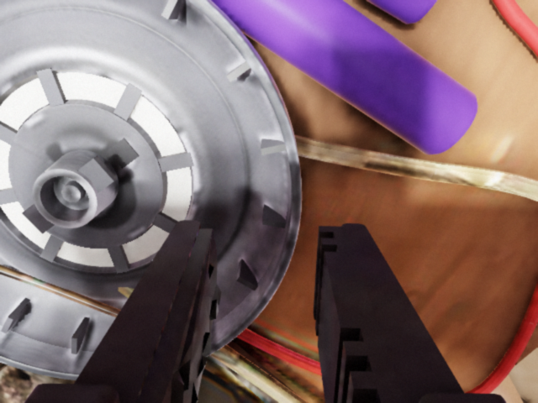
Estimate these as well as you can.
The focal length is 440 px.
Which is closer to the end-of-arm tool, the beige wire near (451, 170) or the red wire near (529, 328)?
the beige wire

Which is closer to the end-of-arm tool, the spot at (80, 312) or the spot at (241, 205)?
the spot at (241, 205)

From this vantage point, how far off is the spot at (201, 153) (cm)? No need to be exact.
roughly 10 centimeters

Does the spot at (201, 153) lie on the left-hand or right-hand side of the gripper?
left

